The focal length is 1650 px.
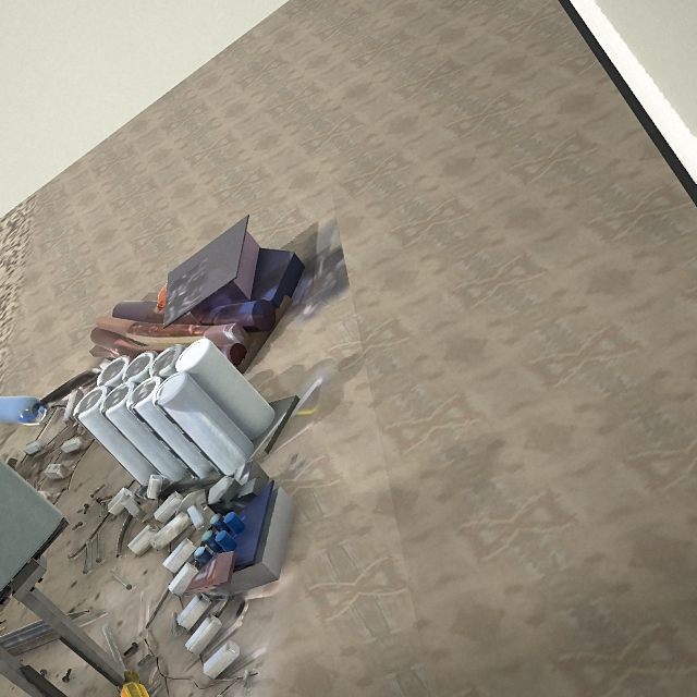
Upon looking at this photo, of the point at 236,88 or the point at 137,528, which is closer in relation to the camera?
the point at 137,528

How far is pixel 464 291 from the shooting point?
1.287 metres

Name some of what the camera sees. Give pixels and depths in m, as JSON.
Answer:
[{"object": "white capacitor bank", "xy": [175, 405], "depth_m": 1.262}, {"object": "dark rectangular block", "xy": [230, 282], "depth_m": 1.460}, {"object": "dark blue case", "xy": [282, 281], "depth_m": 1.477}]

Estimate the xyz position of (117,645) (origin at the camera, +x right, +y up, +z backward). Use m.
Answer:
(-0.173, -0.221, -1.228)

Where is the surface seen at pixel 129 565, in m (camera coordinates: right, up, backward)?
(-0.174, -0.173, -1.307)

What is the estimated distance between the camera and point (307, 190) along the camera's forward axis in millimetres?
1643

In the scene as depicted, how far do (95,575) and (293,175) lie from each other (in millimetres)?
534

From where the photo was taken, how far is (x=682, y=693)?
0.836m

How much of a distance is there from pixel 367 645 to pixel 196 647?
16.0 cm

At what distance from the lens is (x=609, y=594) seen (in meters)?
0.925

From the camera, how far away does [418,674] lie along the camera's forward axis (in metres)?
0.980

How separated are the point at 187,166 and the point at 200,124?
4.04 inches

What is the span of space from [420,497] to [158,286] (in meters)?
0.662

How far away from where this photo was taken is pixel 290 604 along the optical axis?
1.121 meters

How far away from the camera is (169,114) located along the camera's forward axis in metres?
2.127

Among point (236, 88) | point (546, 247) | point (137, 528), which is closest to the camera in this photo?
point (546, 247)

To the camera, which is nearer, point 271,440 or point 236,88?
point 271,440

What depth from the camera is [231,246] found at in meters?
1.518
